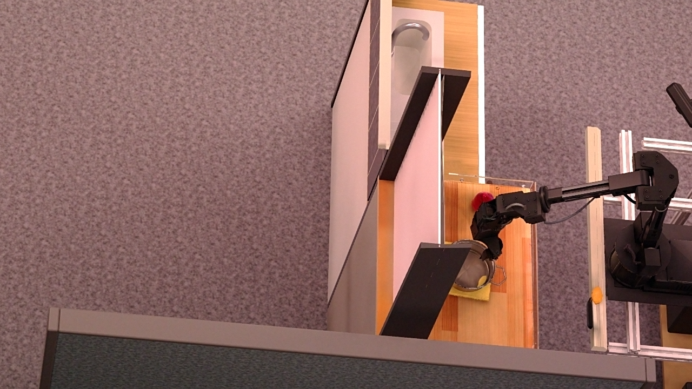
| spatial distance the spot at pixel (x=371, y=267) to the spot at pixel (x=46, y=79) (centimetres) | 104 |
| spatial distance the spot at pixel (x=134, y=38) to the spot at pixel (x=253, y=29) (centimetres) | 26 |
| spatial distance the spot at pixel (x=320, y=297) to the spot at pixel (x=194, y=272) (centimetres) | 27 |
